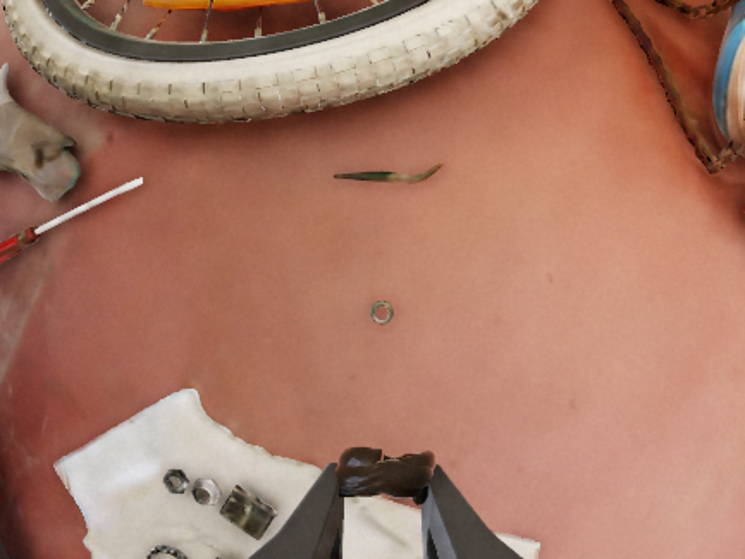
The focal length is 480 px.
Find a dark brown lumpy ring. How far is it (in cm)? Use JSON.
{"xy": [363, 468], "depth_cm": 9.1}
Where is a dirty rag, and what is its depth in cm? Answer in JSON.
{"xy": [14, 147], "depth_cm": 20.4}
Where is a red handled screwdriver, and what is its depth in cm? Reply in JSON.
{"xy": [21, 241], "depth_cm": 23.3}
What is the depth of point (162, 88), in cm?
18.6
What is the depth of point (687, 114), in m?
0.232
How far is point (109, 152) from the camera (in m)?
0.239
